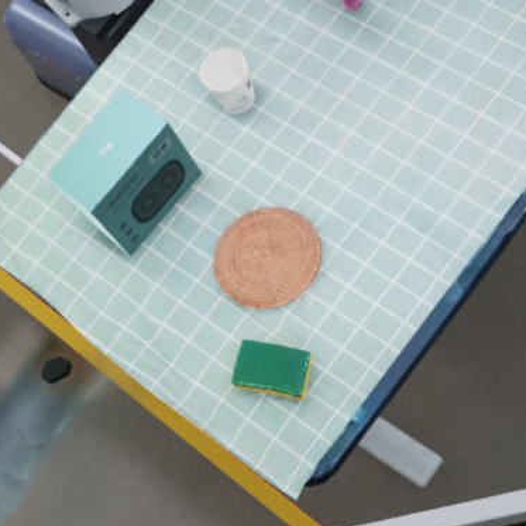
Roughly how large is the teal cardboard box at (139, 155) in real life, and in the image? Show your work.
Physical size ~ 17.4 cm
Edge pixels: (87, 217), (168, 122)
Size in pixels = sqrt((168 - 87)**2 + (217 - 122)**2) = 125 px
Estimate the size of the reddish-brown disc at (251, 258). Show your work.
Physical size ~ 15.7 cm
Edge pixels: (214, 258), (321, 258)
Size in pixels = 321 - 214 = 107 px
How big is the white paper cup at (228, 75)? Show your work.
Physical size ~ 9.5 cm
Edge pixels: (210, 54), (252, 103)
Size in pixels = sqrt((252 - 210)**2 + (103 - 54)**2) = 65 px
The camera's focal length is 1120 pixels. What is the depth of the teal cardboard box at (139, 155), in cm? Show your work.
Distance = focal length * physical size / size in pixels = 1120 * 17.4 / 125 = 155.9 cm
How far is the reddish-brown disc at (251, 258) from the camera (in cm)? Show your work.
Distance = focal length * physical size / size in pixels = 1120 * 15.7 / 107 = 164.3 cm
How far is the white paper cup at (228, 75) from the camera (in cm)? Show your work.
Distance = focal length * physical size / size in pixels = 1120 * 9.5 / 65 = 163.7 cm
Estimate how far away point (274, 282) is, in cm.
157.0
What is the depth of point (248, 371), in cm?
151.3
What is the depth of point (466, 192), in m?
1.544
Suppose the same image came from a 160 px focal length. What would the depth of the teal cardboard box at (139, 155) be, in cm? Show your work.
Distance = focal length * physical size / size in pixels = 160 * 17.4 / 125 = 22.3 cm
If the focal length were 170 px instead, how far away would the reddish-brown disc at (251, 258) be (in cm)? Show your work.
Distance = focal length * physical size / size in pixels = 170 * 15.7 / 107 = 24.9 cm
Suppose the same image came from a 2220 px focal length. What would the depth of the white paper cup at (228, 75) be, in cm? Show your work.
Distance = focal length * physical size / size in pixels = 2220 * 9.5 / 65 = 324.5 cm
